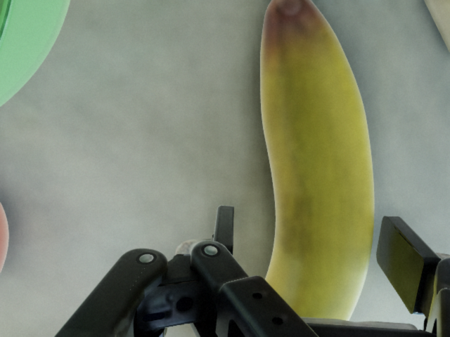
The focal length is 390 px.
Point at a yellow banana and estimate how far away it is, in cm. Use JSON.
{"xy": [327, 118], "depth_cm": 12.7}
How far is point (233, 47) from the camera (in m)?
0.160
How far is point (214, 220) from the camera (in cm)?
18.4
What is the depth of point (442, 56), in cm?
15.7
